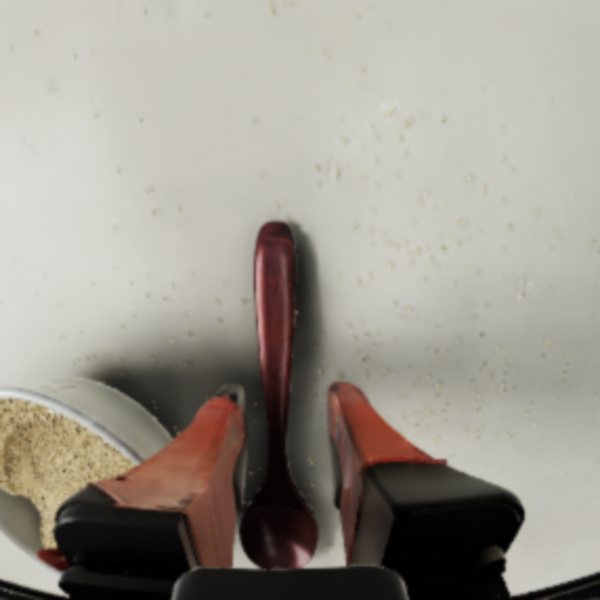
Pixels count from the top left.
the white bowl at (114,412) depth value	129 millimeters.
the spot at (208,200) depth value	140 millimeters.
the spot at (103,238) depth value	146 millimeters.
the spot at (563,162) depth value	125 millimeters.
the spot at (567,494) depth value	171 millimeters.
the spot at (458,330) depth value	148 millimeters.
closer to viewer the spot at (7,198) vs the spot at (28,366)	The spot at (7,198).
